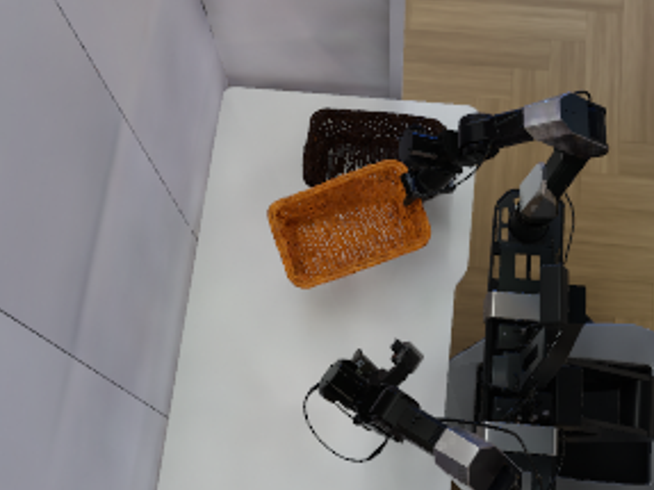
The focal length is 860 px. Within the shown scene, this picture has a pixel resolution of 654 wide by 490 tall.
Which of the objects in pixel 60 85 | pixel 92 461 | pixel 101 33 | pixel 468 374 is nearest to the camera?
pixel 60 85

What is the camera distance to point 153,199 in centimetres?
163.2

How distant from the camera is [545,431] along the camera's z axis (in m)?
1.744

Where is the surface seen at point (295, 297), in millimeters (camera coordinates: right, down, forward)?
(-69, 117, 1890)

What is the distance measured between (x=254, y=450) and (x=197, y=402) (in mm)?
161

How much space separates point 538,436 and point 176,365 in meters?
0.786

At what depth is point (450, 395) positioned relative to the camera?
2.290 meters

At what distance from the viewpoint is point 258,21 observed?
1867 mm

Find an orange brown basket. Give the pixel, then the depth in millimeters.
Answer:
(317, 208), 1774 millimeters

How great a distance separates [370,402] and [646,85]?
76.09 inches

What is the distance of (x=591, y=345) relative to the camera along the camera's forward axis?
7.573 feet

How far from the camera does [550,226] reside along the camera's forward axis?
6.251ft

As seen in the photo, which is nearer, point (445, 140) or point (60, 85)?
point (60, 85)

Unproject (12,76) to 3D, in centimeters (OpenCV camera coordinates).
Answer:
(-36.9, -19.6, 105.6)

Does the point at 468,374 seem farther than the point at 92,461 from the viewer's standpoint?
Yes

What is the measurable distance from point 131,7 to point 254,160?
628 millimetres

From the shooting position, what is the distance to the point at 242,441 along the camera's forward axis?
1788mm

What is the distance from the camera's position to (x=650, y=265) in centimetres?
263.8
